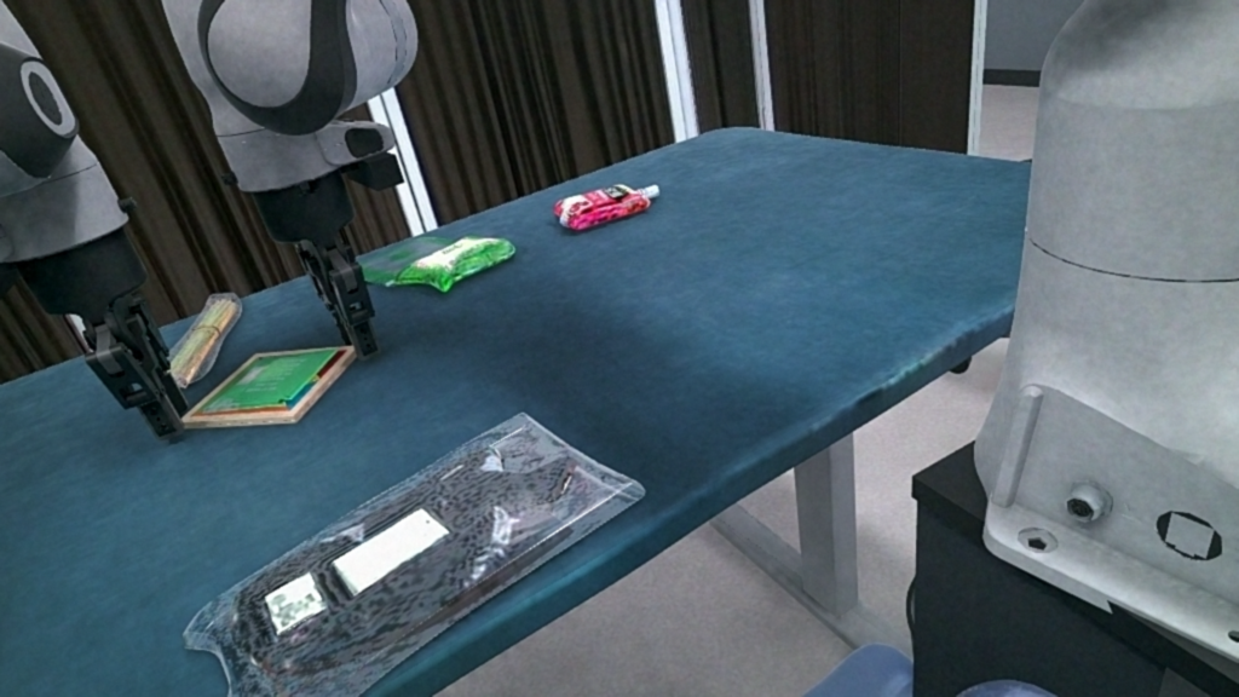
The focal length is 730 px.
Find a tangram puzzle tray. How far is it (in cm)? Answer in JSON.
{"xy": [203, 420], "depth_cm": 63.3}
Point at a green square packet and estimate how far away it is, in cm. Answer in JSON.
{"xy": [270, 373], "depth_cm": 67.8}
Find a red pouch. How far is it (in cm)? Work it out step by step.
Position in the image: (599, 202)
Edge pixels: (560, 217), (644, 194)
Size in pixels = √((644 - 560)² + (217 - 194)²) = 87 px
True size ≈ 10.9 cm
Depth = focal length × true size / size in pixels = 730 × 10.9 / 87 = 91.5 cm
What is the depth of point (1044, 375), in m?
0.330
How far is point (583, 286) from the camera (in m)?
0.756
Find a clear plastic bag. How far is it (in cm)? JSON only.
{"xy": [335, 579], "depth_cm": 41.4}
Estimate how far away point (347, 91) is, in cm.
48.6
